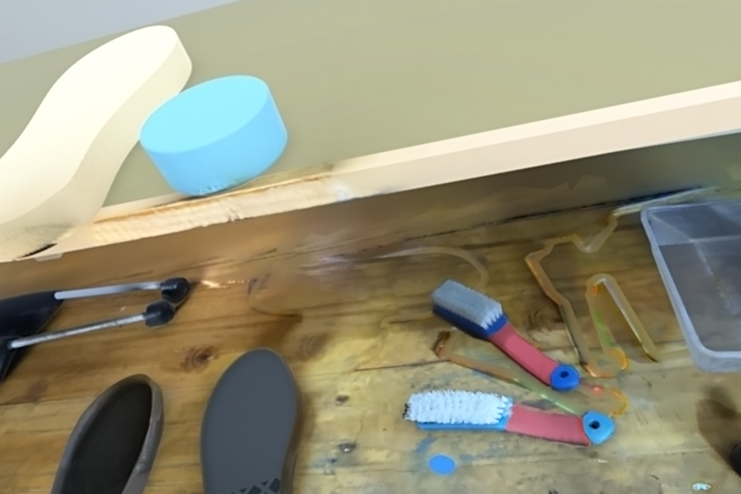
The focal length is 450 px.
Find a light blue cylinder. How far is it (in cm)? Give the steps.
Location: (221, 149)
Endpoints: (154, 162), (277, 110)
Apparent size = √((277 − 154)² + (162 − 110)²) = 134 px
True size ≈ 7.1 cm
Distance = focal length × true size / apparent size = 450 × 7.1 / 134 = 23.8 cm
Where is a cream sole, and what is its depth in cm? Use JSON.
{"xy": [26, 187], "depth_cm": 25.3}
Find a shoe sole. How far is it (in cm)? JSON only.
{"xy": [252, 470], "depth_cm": 40.8}
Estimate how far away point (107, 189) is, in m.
0.28
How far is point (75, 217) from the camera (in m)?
0.25
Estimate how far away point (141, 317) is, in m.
0.56
